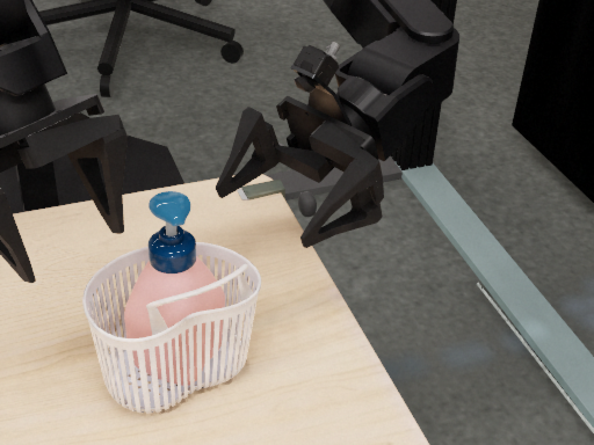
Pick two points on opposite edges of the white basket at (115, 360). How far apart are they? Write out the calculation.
True size ≈ 13.1 cm
Edges: (95, 345), (257, 299)
Size in pixels = sqrt((257 - 95)^2 + (345 - 299)^2) = 168 px
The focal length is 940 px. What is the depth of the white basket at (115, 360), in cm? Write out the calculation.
Depth = focal length * true size / size in pixels = 940 * 13.1 / 168 = 73.3 cm
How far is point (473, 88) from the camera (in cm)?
246.8
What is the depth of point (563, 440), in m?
1.54
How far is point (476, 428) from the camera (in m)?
1.56
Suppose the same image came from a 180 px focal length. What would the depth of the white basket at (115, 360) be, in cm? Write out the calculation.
Depth = focal length * true size / size in pixels = 180 * 13.1 / 168 = 14.0 cm
